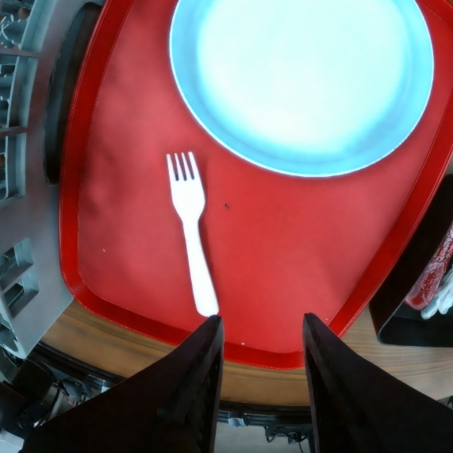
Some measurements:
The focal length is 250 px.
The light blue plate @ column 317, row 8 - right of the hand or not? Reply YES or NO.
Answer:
YES
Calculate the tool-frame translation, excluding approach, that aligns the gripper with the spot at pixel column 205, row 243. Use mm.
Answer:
48 mm left / 19 mm down
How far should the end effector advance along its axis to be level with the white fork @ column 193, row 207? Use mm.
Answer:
109 mm
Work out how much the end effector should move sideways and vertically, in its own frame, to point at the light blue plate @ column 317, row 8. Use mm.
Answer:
39 mm right / 166 mm up
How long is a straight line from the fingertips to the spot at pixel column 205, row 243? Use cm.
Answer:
12.5 cm
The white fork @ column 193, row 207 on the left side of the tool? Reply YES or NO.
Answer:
YES
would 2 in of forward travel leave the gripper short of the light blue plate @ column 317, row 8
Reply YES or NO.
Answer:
YES
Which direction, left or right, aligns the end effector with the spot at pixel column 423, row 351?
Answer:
Right
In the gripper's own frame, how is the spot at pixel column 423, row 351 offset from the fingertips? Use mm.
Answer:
254 mm right / 229 mm down / 138 mm forward
